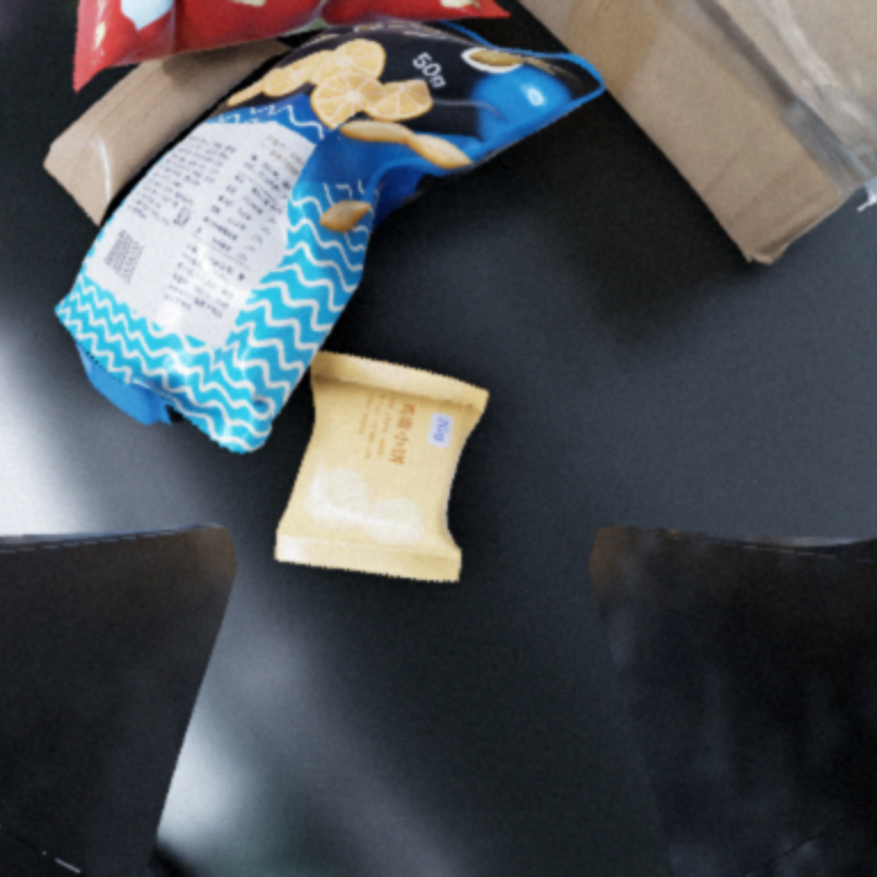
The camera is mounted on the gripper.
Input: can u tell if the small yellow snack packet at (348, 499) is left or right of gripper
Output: Left
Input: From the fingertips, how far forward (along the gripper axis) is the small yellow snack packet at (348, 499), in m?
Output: Around 0.066 m
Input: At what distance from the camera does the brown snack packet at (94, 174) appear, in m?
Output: Around 0.218 m
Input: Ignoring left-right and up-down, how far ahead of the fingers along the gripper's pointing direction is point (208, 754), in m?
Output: Around 0.011 m
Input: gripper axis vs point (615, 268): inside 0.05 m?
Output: No
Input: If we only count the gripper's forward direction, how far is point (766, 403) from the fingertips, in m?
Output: Around 0.120 m
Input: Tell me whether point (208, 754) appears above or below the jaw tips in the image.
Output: Below
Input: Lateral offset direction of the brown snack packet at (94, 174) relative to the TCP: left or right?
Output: Left
